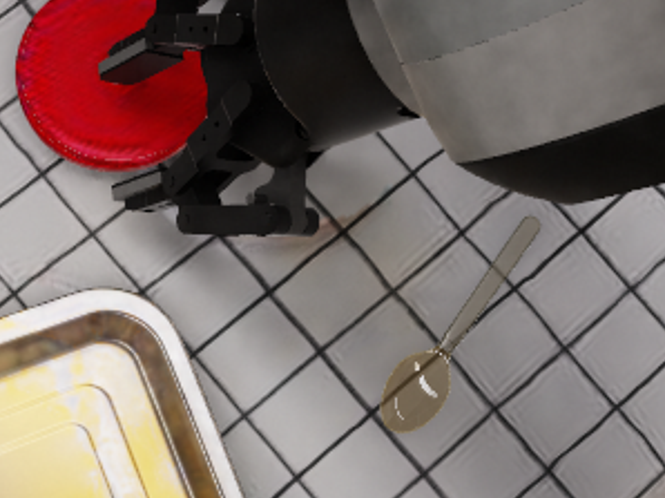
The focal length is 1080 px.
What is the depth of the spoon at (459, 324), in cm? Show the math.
Physical span ≈ 13.1 cm
Edge pixels: (390, 429), (532, 216)
Span in the image = √((532 − 390)² + (429 − 216)²) = 256 px
Depth = focal length × physical span ÷ span in the image = 1080 × 13.1 ÷ 256 = 55.3 cm
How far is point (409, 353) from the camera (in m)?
0.527
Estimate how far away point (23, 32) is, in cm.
53.6
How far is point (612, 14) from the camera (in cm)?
21.2
